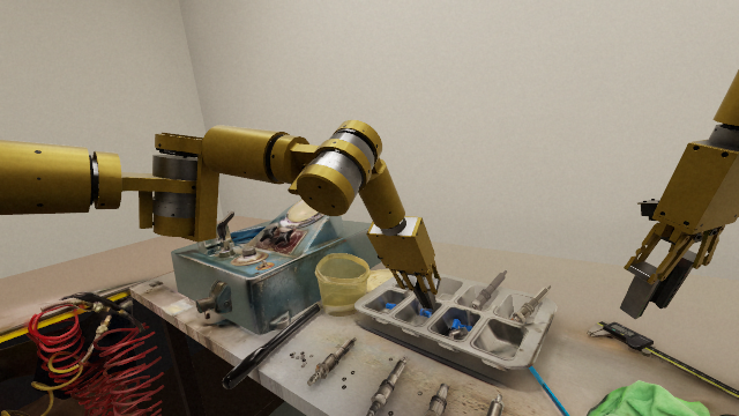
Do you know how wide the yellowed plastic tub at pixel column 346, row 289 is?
0.108 metres.
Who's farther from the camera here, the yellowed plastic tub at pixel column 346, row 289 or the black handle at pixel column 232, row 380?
The yellowed plastic tub.
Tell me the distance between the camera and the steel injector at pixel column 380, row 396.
0.433 metres.
